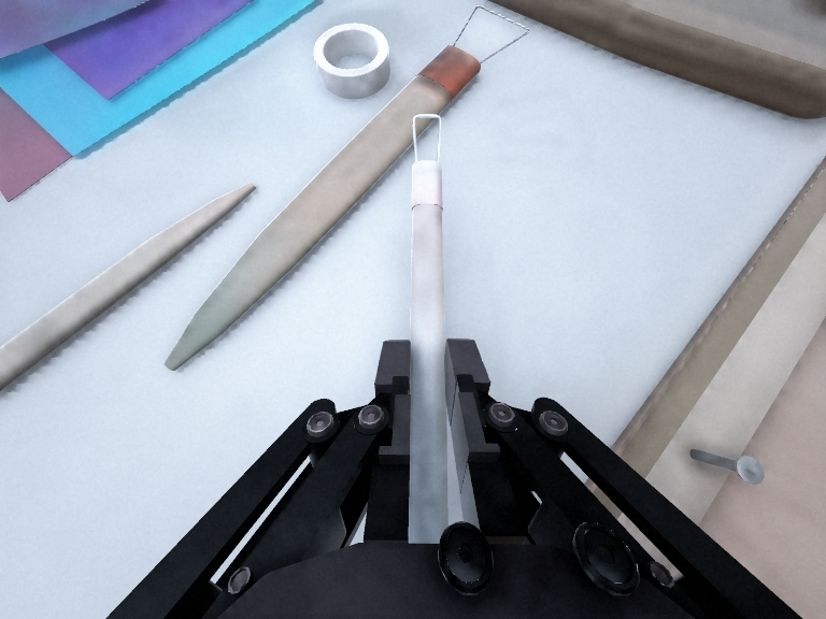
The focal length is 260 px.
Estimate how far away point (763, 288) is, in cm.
11.2
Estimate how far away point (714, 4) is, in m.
0.147
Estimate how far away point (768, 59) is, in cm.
13.9
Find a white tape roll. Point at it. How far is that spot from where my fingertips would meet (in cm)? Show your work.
Where the fingertips would meet: pixel (427, 353), depth ~ 8.4 cm
White tape roll: pixel (360, 85), depth ~ 15.4 cm
Ahead = object depth - fingertip depth = 15.4 - 8.4 = 7.0 cm
Right of the fingertips ~ -3.6 cm
Down from the fingertips ~ -14.9 cm
Straight-line distance = sqrt(ahead**2 + right**2 + down**2) = sqrt(7.0**2 + (-3.6)**2 + (-14.9)**2) = 16.9 cm
